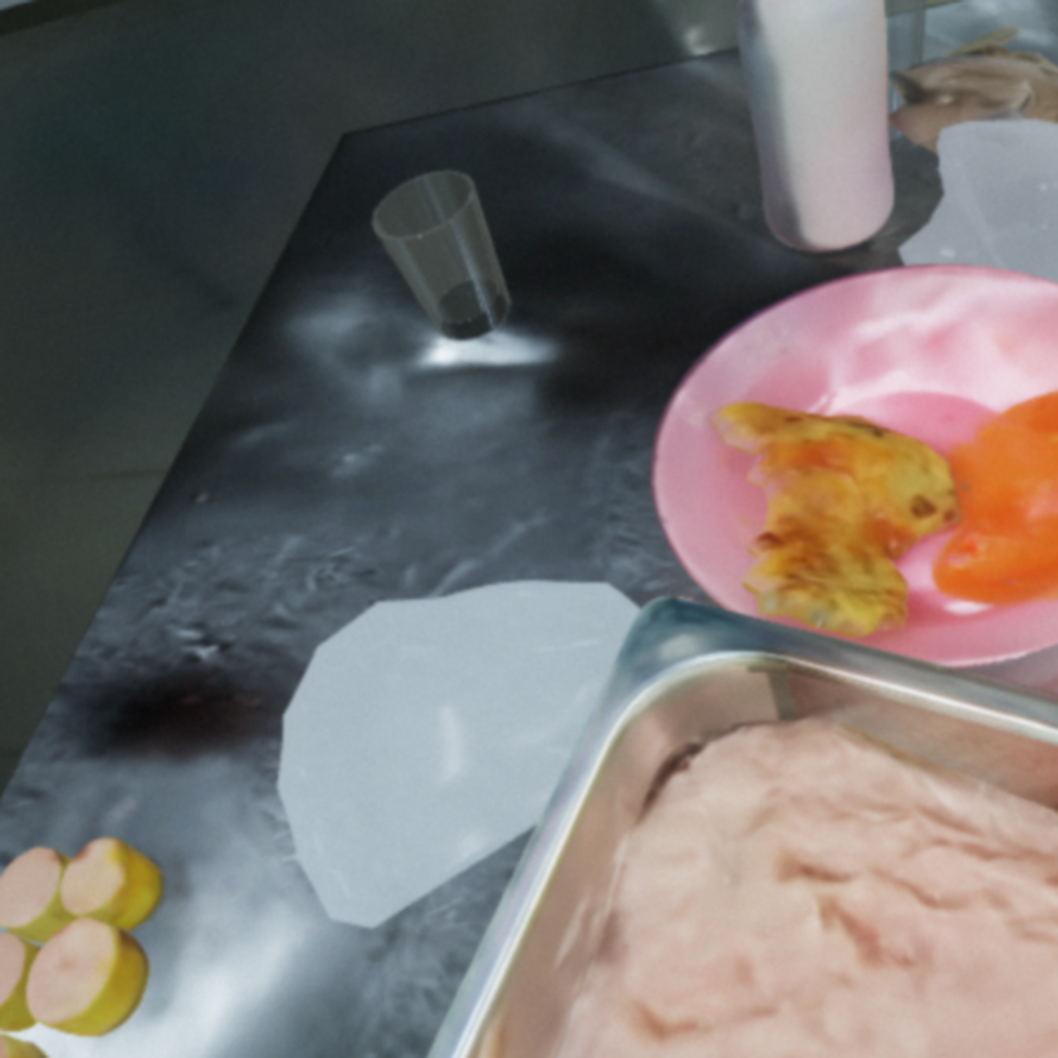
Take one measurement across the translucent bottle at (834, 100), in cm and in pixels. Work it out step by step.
True size ≈ 7.0 cm
Edge pixels: (751, 111), (886, 94)
Apparent size = √((886 − 751)² + (111 − 94)²) = 136 px
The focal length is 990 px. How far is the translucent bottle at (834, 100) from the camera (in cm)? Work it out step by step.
Distance = focal length × true size ÷ apparent size = 990 × 7.0 ÷ 136 = 51.0 cm
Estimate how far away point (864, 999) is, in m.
0.303
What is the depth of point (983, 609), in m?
0.392
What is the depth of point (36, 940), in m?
0.439
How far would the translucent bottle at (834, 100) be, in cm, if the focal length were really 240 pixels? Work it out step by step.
Distance = focal length × true size ÷ apparent size = 240 × 7.0 ÷ 136 = 12.4 cm
